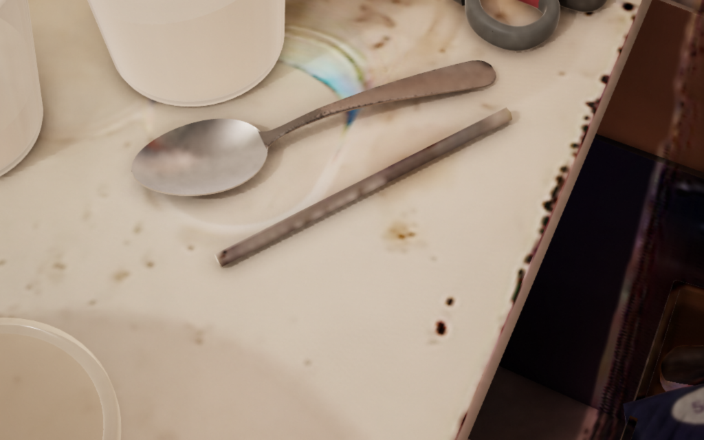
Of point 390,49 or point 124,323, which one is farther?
point 390,49

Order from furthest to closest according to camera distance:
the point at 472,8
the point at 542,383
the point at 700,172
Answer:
the point at 542,383, the point at 700,172, the point at 472,8

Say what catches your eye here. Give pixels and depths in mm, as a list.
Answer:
- thin rod (365, 188): 549 mm
- metal spoon (207, 142): 568 mm

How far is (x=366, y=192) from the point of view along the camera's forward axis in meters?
0.550

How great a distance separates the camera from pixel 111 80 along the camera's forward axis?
1.966 ft

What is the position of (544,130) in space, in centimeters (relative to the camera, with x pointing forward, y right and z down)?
(57.2, 8.7, -4.0)

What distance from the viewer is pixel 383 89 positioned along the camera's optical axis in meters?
0.573

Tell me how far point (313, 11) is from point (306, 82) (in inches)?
1.81

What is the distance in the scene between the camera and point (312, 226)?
0.546m

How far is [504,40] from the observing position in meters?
0.593

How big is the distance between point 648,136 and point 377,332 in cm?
62.7

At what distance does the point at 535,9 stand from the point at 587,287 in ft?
2.136

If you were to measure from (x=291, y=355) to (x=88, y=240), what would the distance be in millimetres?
106

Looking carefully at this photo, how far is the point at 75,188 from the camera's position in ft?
1.846

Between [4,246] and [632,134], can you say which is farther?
[632,134]

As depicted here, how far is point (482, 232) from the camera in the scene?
54.1 centimetres

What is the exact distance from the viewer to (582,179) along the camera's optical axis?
114.3 centimetres

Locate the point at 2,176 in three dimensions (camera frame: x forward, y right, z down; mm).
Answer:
(568, -156, -20)
